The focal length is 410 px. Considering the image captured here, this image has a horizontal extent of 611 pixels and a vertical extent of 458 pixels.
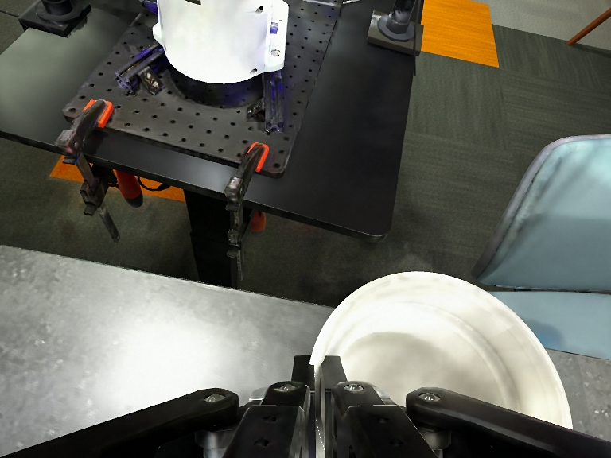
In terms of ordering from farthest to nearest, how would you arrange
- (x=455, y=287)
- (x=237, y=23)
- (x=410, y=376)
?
1. (x=237, y=23)
2. (x=410, y=376)
3. (x=455, y=287)

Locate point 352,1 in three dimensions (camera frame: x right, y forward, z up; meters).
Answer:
(0.088, 0.772, 0.431)

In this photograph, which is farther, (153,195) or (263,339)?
(153,195)

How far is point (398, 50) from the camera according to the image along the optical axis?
708mm

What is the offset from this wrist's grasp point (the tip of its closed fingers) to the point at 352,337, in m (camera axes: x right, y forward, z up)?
(0.015, 0.018, 0.012)

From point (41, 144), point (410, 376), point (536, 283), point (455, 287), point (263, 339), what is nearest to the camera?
point (455, 287)

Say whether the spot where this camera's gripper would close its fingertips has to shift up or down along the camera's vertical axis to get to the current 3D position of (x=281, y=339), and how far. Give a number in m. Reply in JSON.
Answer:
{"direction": "down", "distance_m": 0.028}

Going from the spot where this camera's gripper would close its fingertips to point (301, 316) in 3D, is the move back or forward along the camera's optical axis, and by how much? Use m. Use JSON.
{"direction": "forward", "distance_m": 0.176}

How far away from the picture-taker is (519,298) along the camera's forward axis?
2.592 feet

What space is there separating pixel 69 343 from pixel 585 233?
2.520ft

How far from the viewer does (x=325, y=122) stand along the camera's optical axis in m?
0.605

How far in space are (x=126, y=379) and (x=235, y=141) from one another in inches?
13.64

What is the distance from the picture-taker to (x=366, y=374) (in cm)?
25.0

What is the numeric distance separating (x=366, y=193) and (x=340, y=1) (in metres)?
0.423

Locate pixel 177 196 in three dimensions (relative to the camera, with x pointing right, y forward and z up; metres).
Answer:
(-0.474, 1.510, 0.120)

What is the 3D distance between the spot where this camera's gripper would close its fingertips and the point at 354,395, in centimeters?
5.2

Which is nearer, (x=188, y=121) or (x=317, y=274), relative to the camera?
(x=188, y=121)

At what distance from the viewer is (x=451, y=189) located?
67.20 inches

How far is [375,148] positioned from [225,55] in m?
0.240

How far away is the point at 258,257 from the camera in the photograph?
4.689 feet

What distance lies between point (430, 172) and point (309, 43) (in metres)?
1.192

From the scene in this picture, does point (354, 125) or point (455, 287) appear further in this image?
point (354, 125)

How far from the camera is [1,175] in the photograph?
145.8cm

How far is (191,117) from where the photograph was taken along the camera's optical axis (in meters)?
0.560

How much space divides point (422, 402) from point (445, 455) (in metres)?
0.019

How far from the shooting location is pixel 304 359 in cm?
14.4

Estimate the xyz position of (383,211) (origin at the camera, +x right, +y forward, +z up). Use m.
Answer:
(0.102, 0.535, 0.023)
